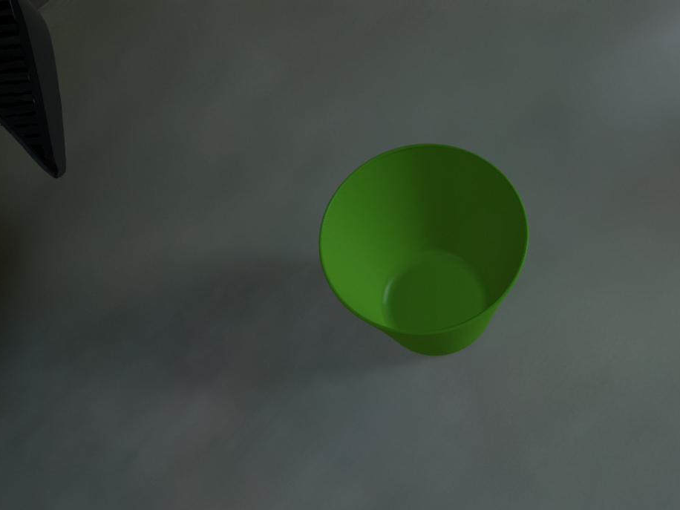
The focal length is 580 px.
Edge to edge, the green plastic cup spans 88 millimetres.
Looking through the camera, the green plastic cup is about 300 millimetres away.
